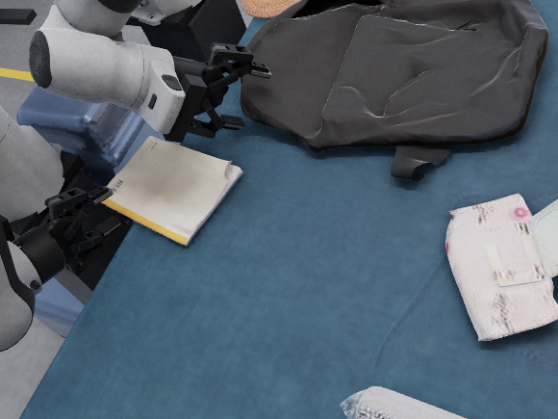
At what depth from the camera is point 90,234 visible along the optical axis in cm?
97.2

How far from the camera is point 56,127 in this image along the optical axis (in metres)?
1.14

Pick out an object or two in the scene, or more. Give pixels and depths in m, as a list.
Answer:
- black backpack (404, 36): 1.012 m
- white notebook (149, 196): 0.990 m

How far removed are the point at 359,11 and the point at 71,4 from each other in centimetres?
47.8

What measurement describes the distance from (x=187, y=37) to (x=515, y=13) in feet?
1.96

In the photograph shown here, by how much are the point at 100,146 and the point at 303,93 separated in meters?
0.40

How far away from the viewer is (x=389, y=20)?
3.393 feet

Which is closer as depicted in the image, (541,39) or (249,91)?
(541,39)

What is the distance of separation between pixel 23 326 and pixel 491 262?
53.6 centimetres

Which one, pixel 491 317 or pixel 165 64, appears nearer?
pixel 491 317

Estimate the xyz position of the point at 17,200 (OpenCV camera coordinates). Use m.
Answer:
(-0.423, -0.014, 1.003)

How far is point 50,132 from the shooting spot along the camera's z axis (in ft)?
3.81

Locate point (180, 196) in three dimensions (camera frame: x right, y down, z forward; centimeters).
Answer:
(-15.1, -1.9, 97.1)

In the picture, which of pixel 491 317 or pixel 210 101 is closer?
pixel 491 317

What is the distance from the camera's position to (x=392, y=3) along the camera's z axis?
3.479ft

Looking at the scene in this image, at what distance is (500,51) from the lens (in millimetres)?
946

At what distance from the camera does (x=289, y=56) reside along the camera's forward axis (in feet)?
3.35

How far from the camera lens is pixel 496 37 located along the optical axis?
97.1 cm
